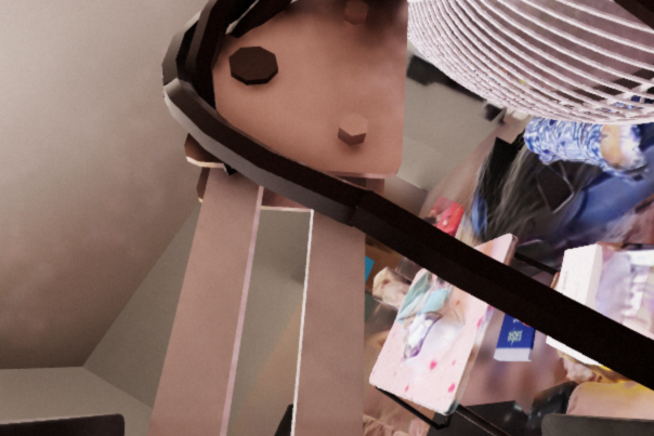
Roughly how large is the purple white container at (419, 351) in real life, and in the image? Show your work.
Actual size ≈ 16.3 cm
Edges: (405, 364), (452, 307)
Apparent size = √((452 − 405)² + (364 − 307)²) = 74 px
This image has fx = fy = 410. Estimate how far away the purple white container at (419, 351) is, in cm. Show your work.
Distance from the camera = focal length × actual size ÷ apparent size = 410 × 16.3 ÷ 74 = 90.3 cm
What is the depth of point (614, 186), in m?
0.922
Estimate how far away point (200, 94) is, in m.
0.075
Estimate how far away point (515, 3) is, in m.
0.129
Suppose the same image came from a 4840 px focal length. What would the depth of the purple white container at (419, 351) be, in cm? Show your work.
Distance from the camera = focal length × actual size ÷ apparent size = 4840 × 16.3 ÷ 74 = 1066.1 cm
